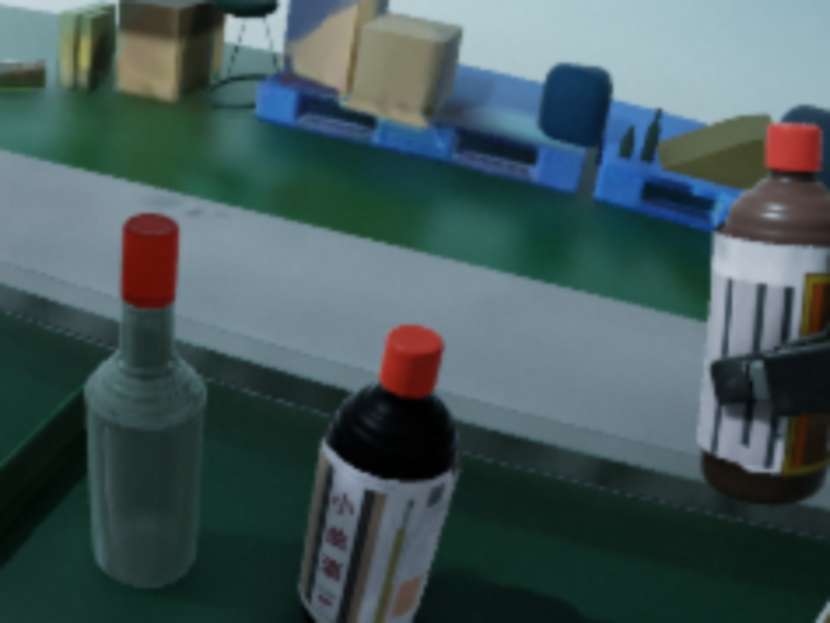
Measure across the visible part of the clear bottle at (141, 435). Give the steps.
Physical size: about 6.3 cm
Opposite edges: (88, 435), (202, 435)
Size in pixels = 202 - 88 = 114 px
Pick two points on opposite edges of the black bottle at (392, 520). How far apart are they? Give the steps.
Physical size: about 7.0 cm
Opposite edges: (312, 504), (440, 530)
Size in pixels = sqrt((440 - 312)^2 + (530 - 504)^2) = 131 px
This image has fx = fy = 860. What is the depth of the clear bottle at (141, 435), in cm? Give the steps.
Distance from the camera = focal length * physical size / size in pixels = 860 * 6.3 / 114 = 47.5 cm
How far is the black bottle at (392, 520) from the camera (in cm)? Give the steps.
Distance from the camera = focal length * physical size / size in pixels = 860 * 7.0 / 131 = 46.0 cm
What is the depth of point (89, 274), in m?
0.813
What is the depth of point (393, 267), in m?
0.924
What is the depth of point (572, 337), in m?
0.830
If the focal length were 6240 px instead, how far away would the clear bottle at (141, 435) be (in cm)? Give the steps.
Distance from the camera = focal length * physical size / size in pixels = 6240 * 6.3 / 114 = 344.8 cm
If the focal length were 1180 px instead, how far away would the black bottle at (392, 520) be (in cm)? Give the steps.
Distance from the camera = focal length * physical size / size in pixels = 1180 * 7.0 / 131 = 63.1 cm
